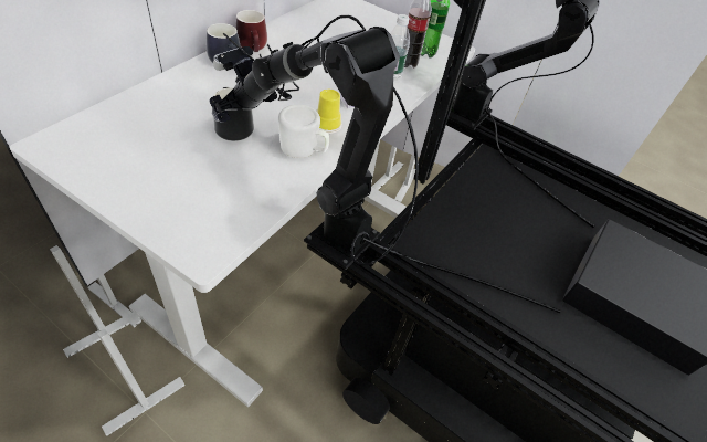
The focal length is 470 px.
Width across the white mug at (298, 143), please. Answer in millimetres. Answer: Something like 98mm.
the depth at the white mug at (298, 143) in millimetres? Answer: Roughly 1048mm.
